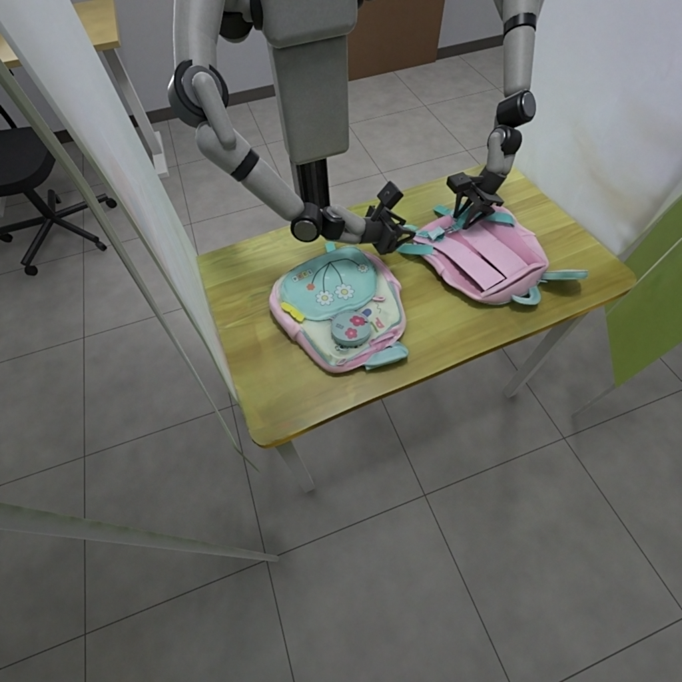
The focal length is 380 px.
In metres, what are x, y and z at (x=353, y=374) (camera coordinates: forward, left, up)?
(0.835, -0.029, -0.074)

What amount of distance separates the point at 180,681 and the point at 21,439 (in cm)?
111.5

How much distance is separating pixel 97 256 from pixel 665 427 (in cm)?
280.1

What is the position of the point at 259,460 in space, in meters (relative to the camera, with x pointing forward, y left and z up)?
(1.478, 0.318, -0.467)

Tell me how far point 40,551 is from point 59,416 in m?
0.52

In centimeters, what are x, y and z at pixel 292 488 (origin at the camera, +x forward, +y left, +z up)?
(142.0, 18.3, -55.3)

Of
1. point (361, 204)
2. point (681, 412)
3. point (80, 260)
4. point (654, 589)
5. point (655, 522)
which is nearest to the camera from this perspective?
point (361, 204)

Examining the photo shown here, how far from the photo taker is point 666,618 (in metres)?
1.18

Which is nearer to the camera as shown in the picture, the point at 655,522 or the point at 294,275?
the point at 294,275

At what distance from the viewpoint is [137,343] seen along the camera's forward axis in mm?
1781

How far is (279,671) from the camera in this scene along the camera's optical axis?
45.17 inches

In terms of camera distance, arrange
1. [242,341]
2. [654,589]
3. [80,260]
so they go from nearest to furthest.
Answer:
1. [242,341]
2. [654,589]
3. [80,260]

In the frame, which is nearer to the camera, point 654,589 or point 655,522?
point 654,589

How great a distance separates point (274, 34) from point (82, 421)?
62.29 inches

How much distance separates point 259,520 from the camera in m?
1.37

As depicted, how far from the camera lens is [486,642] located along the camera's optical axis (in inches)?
45.86

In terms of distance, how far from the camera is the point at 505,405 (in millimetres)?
1556

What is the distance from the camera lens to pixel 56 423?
1590 mm

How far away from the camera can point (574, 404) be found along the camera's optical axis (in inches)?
60.96

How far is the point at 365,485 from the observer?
1.42 metres

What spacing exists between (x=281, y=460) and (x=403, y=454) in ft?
1.56

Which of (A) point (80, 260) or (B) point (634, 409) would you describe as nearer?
(B) point (634, 409)

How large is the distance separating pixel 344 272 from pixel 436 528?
3.224 ft
